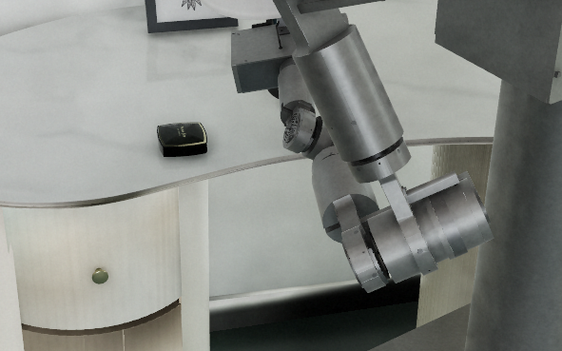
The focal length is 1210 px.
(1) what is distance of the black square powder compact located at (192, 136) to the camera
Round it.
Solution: 1.7 meters.
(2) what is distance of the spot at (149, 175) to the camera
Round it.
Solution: 1.7 meters.
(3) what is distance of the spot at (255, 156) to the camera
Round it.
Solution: 1.7 meters.
